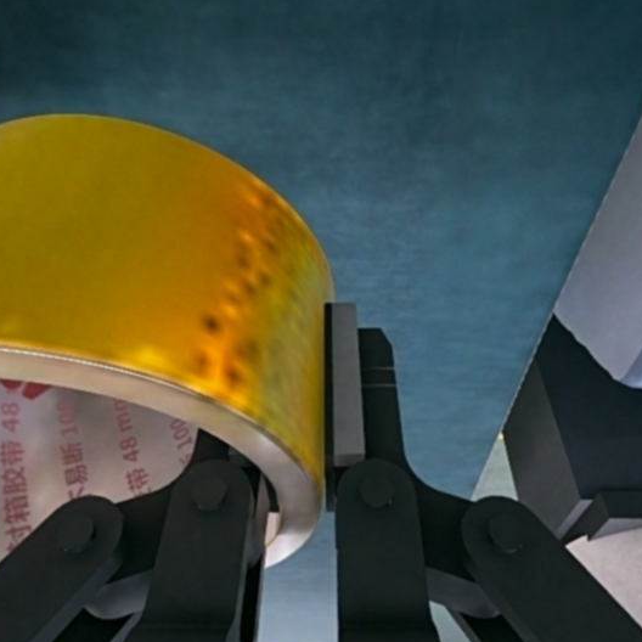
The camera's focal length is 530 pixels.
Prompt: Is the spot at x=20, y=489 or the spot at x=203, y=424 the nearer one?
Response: the spot at x=203, y=424

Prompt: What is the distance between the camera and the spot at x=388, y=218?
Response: 22.4 cm

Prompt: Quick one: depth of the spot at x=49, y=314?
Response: 6.4 cm

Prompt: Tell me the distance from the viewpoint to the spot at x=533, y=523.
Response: 7.7 cm

